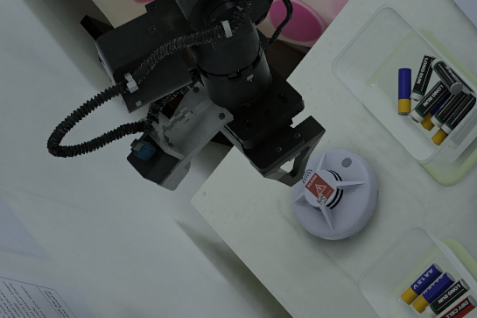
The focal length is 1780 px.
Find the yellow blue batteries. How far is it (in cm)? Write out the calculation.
Location: (432, 289)
Endpoints: (415, 309), (451, 276)
Span in pixels = √((451 − 415)² + (309 − 276)²) = 49 px
Actual span ≈ 5.1 cm
Depth = focal length × actual span / span in pixels = 1780 × 5.1 / 49 = 185.3 cm
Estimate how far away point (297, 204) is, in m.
1.920
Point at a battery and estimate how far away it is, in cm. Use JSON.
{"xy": [420, 116], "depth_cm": 186.0}
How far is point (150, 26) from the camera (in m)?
1.426
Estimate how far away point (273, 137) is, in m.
1.521
